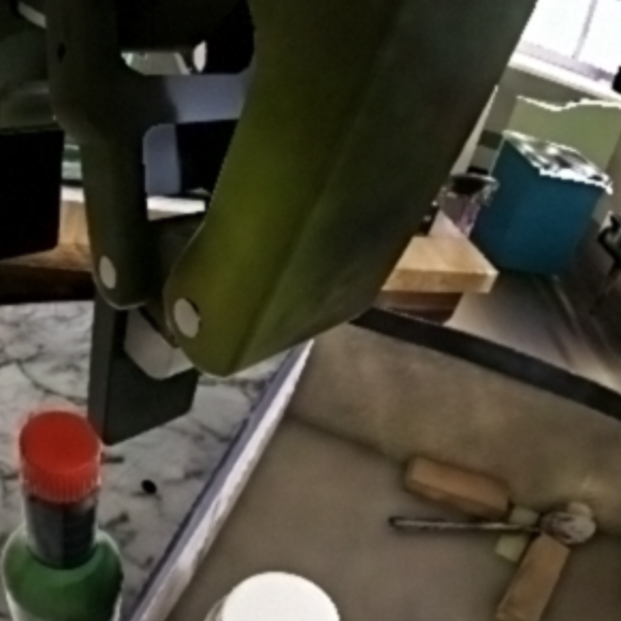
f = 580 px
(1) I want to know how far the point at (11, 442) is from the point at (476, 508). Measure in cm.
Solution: 31.5 centimeters
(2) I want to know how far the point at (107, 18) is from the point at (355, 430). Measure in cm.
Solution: 37.9 centimeters
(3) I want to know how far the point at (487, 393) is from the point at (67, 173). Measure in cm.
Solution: 38.1 centimeters
